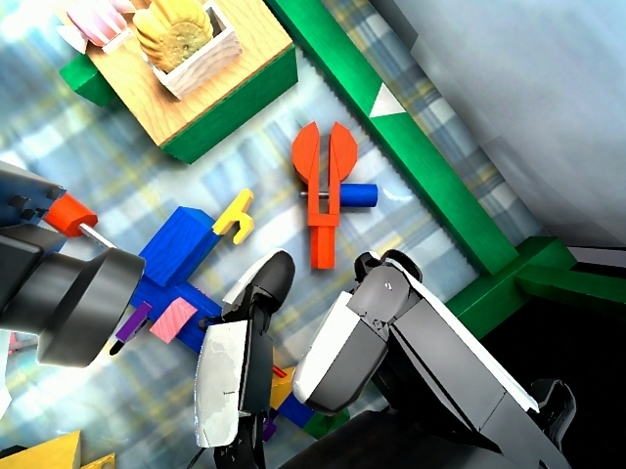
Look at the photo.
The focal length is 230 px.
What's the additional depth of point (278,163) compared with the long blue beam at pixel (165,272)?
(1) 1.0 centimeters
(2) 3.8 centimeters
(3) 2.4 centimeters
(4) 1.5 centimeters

(2)

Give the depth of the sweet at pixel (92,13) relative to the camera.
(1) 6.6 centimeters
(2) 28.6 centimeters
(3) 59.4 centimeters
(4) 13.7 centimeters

(4)

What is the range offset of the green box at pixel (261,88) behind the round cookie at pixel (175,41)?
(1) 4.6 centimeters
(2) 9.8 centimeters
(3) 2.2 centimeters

(1)

